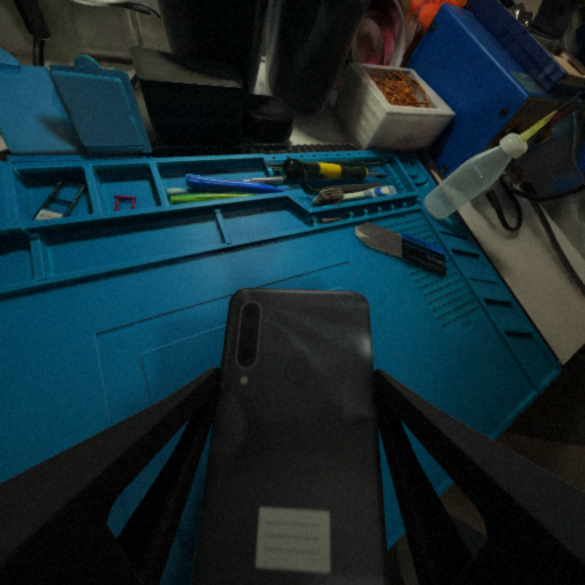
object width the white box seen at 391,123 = 0.149 m
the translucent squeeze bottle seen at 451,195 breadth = 0.036 m
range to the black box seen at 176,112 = 0.179 m
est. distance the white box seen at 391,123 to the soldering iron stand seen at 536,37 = 0.184 m
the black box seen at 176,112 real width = 0.076 m
